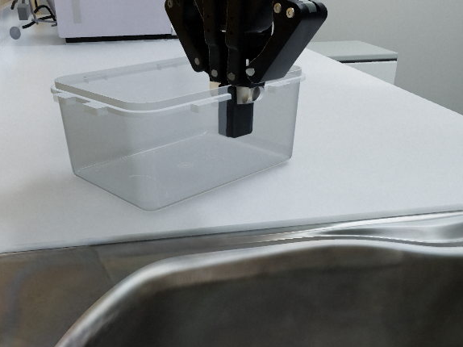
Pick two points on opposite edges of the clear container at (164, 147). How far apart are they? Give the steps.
Actual size ≈ 18.7 cm
Edges: (67, 150), (296, 113)
Apparent size = √((296 − 67)² + (150 − 113)²) = 232 px
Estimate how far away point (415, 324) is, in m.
0.372
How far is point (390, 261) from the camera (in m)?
0.344
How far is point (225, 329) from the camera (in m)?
0.344
